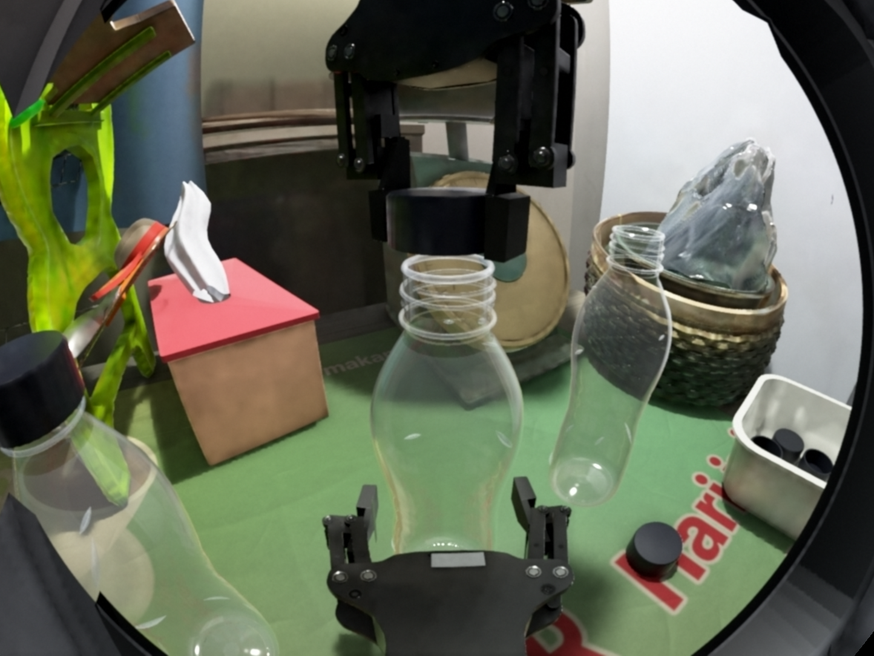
Checking alignment with the pink lidded tissue box at pixel x=253, y=386: does the arm go left or right? Answer: Left, judging by the image.
In this wrist-cam shot, should you move up or down to point straight at the clear plastic bottle at pixel x=613, y=310? Answer: Up, toward the clear plastic bottle at pixel x=613, y=310.
How far are the gripper fingertips from the green dish rack at pixel x=48, y=135? Answer in centimeters. Roughly is fine. Answer: My estimate: 39 cm.
